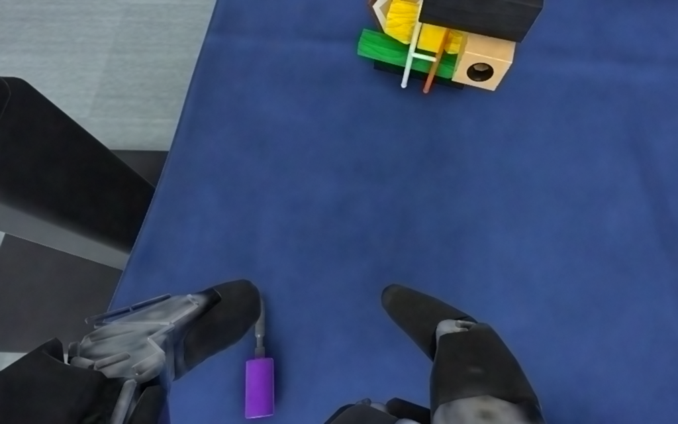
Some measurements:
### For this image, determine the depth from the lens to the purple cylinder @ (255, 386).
167 mm

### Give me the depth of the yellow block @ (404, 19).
192 mm

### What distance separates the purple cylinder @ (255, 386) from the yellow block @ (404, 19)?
210 mm

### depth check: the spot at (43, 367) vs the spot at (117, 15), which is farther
The spot at (117, 15)

